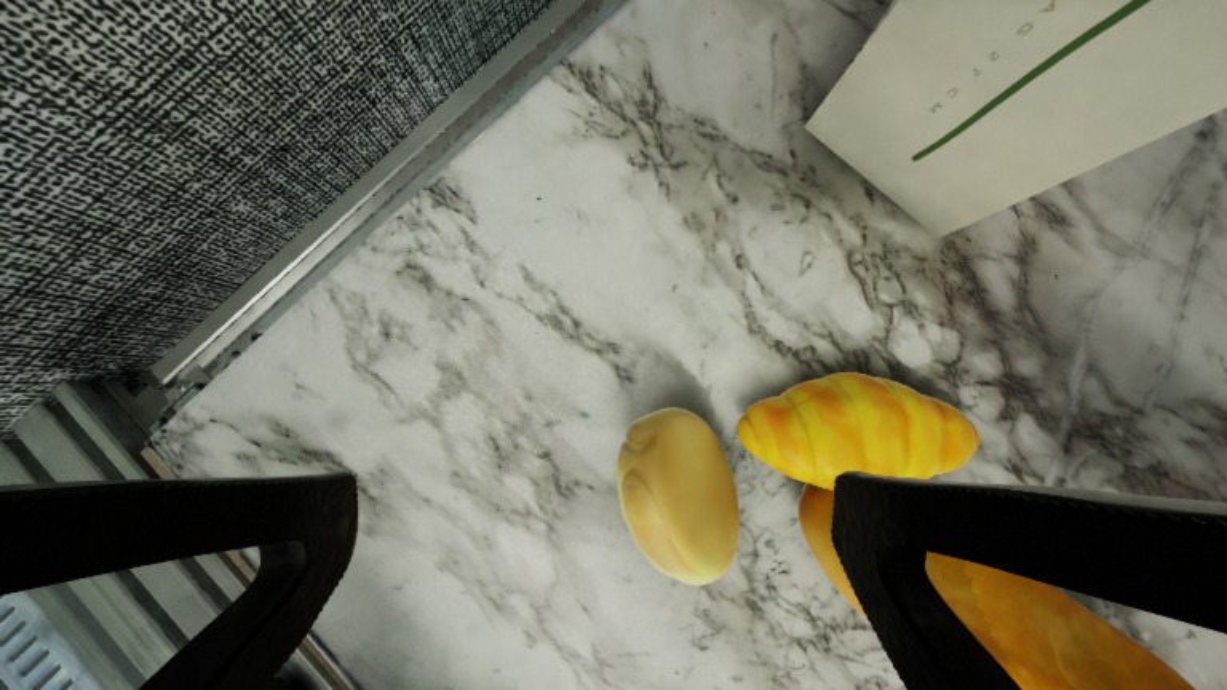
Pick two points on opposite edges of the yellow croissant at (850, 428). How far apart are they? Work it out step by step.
Actual size: about 12.1 cm
Edge pixels: (741, 442), (964, 415)
Apparent size = sqrt((964 - 741)^2 + (442 - 415)^2) = 225 px
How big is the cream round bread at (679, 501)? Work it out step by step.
Actual size: about 7.9 cm
Edge pixels: (650, 413), (707, 584)
Apparent size = sqrt((707 - 650)^2 + (584 - 413)^2) = 180 px
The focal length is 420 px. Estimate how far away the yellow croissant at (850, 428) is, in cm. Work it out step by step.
Depth = focal length * actual size / apparent size = 420 * 12.1 / 225 = 22.6 cm
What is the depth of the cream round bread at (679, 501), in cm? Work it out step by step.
Depth = focal length * actual size / apparent size = 420 * 7.9 / 180 = 18.4 cm
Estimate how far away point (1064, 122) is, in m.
0.18
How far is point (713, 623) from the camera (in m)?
0.24
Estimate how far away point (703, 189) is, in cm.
27.1
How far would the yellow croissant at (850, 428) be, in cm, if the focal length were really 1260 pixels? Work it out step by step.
Depth = focal length * actual size / apparent size = 1260 * 12.1 / 225 = 67.8 cm
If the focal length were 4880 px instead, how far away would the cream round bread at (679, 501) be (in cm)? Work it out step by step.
Depth = focal length * actual size / apparent size = 4880 * 7.9 / 180 = 214.2 cm
